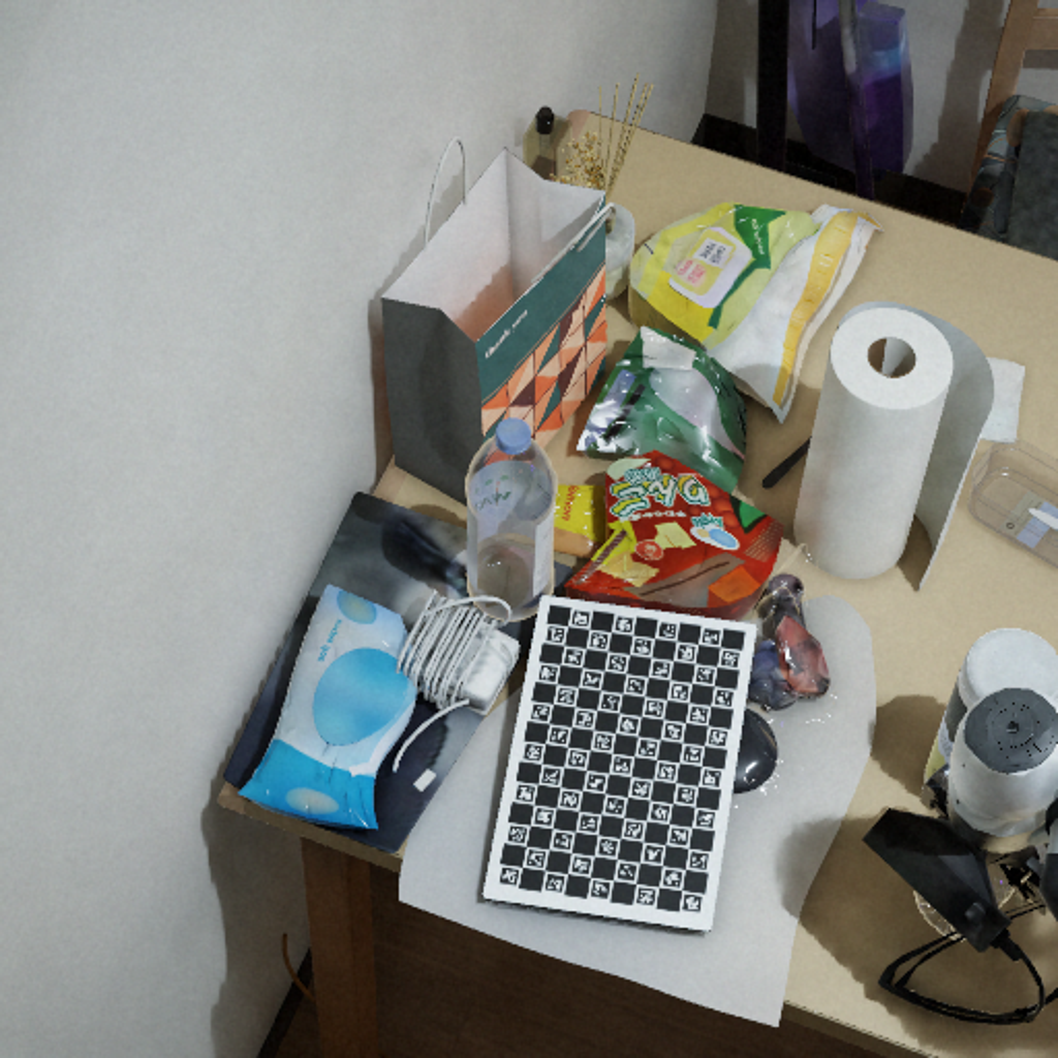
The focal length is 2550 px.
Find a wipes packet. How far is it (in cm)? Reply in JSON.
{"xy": [341, 751], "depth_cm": 227.5}
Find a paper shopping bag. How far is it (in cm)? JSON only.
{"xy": [503, 319], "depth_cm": 226.1}
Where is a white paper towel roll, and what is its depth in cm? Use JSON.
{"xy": [901, 399], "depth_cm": 220.2}
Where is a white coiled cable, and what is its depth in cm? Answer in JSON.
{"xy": [455, 645], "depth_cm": 234.0}
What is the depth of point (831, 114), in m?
3.459
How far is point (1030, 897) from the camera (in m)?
2.182
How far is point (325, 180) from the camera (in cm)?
205.3
